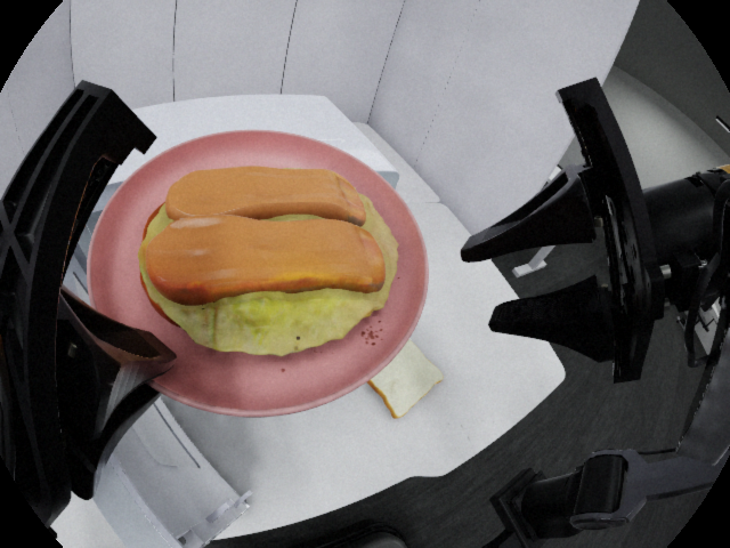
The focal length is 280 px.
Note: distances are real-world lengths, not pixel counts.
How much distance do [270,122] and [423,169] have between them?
636 mm

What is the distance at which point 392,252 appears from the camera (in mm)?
183

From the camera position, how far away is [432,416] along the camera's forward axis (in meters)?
0.393

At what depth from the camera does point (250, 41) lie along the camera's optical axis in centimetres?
68.2

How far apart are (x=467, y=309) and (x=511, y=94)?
0.526 metres

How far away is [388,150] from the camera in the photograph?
974 millimetres

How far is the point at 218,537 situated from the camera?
0.206 m

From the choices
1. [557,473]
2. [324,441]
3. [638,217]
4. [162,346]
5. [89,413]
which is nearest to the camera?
[89,413]

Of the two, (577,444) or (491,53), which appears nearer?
(491,53)

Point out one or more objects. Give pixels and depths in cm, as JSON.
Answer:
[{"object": "lettuce", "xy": [268, 314], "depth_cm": 12.5}, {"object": "orange-brown meat", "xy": [186, 257], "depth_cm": 12.0}]

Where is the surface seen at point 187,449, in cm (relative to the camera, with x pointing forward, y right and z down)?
(22.8, -19.9, 19.7)

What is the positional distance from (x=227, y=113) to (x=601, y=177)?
44.7 cm

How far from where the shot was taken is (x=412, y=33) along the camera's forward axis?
0.740 meters

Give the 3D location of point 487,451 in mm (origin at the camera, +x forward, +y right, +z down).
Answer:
(1039, 571, 826)

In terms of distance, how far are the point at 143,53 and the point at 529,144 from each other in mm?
1205

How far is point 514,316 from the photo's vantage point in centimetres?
14.1

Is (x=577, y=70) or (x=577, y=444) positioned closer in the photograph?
(x=577, y=70)

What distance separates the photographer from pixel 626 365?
4.26 inches
